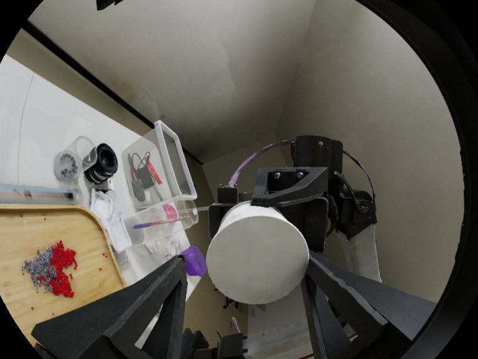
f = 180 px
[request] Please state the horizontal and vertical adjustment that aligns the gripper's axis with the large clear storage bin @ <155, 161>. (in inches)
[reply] Left 8.5 inches; down 1.4 inches.
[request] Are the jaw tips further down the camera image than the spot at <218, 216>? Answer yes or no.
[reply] Yes.
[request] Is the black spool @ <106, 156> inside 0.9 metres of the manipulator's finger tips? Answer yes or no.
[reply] Yes.
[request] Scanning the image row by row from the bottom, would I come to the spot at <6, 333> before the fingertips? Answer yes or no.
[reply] Yes.
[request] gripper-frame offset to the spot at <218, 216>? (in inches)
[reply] Left 0.9 inches; down 1.3 inches; forward 4.0 inches.
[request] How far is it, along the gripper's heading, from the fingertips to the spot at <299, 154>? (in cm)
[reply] 16.9 centimetres.
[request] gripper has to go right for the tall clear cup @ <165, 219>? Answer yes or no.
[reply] No.
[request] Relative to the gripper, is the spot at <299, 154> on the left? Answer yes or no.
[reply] No.
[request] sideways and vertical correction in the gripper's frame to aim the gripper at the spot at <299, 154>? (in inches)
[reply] Right 3.3 inches; up 0.9 inches.
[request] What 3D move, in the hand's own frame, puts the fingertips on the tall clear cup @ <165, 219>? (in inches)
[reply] Left 5.9 inches; down 4.9 inches; forward 9.2 inches.
